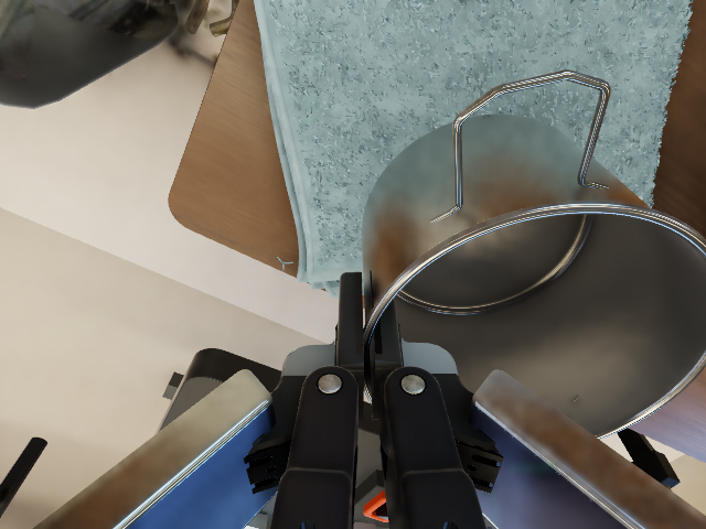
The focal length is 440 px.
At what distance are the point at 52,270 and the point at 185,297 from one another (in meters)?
0.34

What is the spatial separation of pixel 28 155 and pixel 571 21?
3.730 ft

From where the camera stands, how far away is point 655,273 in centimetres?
13.1

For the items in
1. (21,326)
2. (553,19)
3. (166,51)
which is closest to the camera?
(553,19)

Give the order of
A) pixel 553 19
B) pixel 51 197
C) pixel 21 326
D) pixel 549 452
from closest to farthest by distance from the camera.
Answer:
pixel 549 452 → pixel 553 19 → pixel 51 197 → pixel 21 326

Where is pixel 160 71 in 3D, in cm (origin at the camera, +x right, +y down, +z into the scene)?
(-37.3, -37.5, 85.2)

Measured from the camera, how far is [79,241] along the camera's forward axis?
1098 mm

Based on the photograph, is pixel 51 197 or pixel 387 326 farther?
pixel 51 197

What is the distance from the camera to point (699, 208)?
0.770 feet

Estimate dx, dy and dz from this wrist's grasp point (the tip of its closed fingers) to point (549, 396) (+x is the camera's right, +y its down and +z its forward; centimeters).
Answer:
(6.4, 3.6, 1.7)

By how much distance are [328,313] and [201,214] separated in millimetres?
982

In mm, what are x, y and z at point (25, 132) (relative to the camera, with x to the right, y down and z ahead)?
(-694, -280, 934)

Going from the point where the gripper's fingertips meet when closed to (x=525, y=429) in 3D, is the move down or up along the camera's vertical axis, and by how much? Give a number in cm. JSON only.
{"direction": "down", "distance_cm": 2.0}

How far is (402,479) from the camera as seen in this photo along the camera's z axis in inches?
2.91

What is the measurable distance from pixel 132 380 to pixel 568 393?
152.5cm

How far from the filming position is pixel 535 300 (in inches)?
7.24

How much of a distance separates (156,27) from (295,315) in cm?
74.5

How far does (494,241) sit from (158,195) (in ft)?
3.25

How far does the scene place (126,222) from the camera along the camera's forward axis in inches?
41.67

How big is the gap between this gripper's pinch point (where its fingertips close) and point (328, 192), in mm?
88

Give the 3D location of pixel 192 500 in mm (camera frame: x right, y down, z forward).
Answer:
(-28, 42, 78)

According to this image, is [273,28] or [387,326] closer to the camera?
[387,326]

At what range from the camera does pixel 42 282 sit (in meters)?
1.18

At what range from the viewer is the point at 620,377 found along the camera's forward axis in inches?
5.48

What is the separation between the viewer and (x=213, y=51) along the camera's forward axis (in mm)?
828

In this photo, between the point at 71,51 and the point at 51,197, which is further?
the point at 51,197

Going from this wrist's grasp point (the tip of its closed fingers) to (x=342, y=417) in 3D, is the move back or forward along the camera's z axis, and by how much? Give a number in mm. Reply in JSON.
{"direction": "back", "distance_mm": 50}
